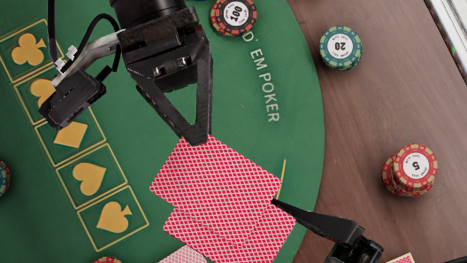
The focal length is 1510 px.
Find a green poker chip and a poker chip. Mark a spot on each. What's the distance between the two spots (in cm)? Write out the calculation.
Green poker chip: at (347, 49), depth: about 143.3 cm
Poker chip: at (232, 21), depth: about 145.0 cm
Offset across the image: about 11.2 cm
Depth offset = 145.0 - 143.3 = 1.7 cm
Total distance = sqrt(offset across the image^2 + depth offset^2) = sqrt(11.2^2 + 1.7^2) = 11.3 cm
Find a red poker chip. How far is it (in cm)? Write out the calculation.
Pixel: (421, 161)
Edge pixels: (394, 166), (437, 166)
Size in the image = 437 - 394 = 43 px
True size: about 3.9 cm
Depth = focal length * true size / size in the image = 1510 * 3.9 / 43 = 137.0 cm
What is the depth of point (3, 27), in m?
1.454
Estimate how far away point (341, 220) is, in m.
1.208
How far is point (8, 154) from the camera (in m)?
1.434
